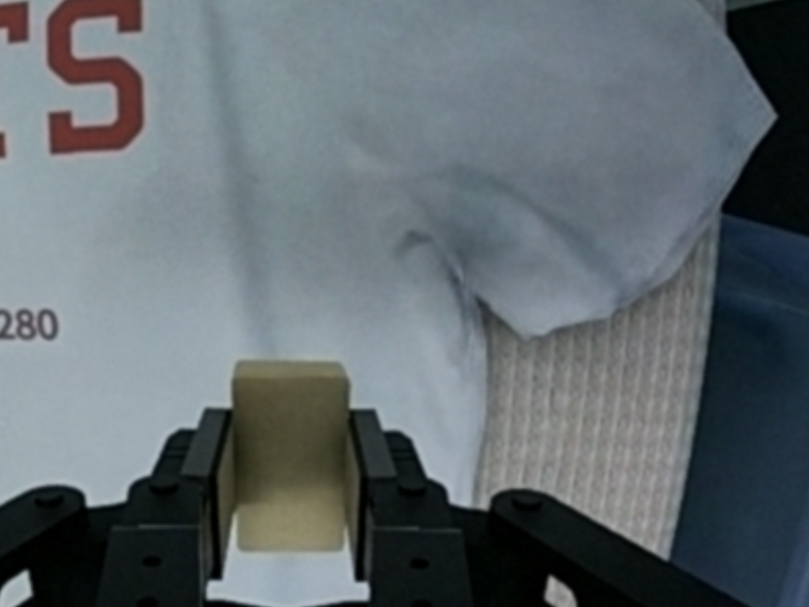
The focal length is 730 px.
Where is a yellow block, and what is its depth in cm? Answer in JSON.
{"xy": [307, 430], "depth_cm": 15.0}
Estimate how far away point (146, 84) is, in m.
0.25
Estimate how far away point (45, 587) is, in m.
0.11
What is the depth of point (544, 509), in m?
0.11
